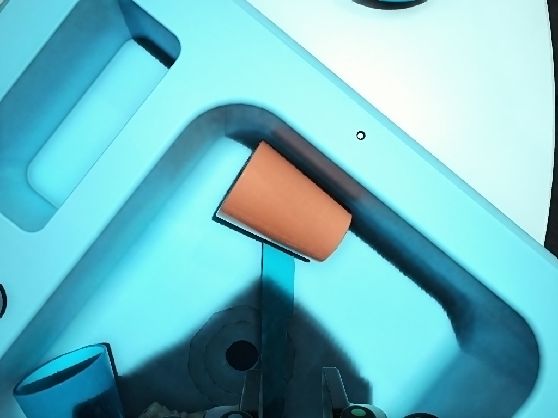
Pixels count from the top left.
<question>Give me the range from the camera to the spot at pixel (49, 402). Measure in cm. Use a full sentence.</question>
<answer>Measured from the camera, the spot at pixel (49, 402) is 17.8 centimetres away.</answer>
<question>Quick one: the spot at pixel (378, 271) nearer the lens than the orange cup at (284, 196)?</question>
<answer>No</answer>
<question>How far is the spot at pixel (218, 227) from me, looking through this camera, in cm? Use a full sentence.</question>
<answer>The estimated depth of the spot at pixel (218, 227) from the camera is 21.5 centimetres.</answer>
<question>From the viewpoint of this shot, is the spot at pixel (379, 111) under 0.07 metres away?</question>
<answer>No</answer>
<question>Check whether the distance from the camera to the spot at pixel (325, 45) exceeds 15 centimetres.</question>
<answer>Yes</answer>
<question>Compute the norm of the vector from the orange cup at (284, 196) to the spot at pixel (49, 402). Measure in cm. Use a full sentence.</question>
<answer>Between the orange cup at (284, 196) and the spot at pixel (49, 402), the distance is 13.3 centimetres.</answer>
